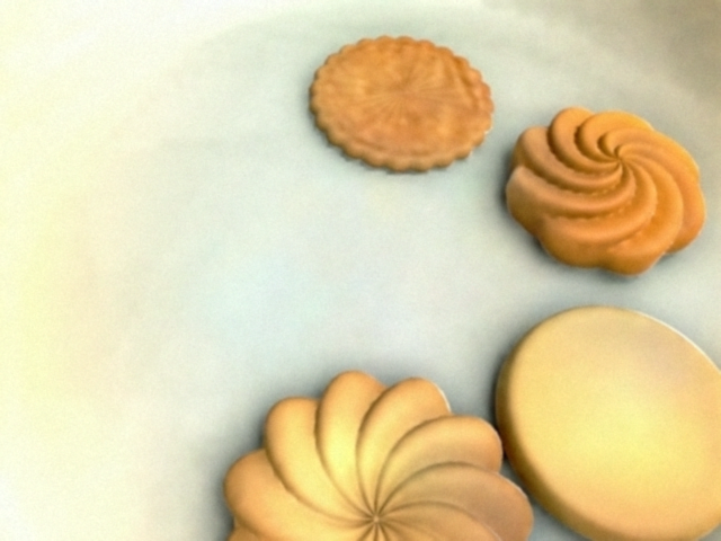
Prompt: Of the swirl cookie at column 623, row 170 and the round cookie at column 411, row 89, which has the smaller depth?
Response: The swirl cookie.

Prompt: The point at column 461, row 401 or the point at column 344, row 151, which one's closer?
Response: The point at column 461, row 401.

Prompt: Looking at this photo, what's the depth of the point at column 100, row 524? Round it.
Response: 9 cm.

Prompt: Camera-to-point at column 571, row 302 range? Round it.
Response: 12 cm.

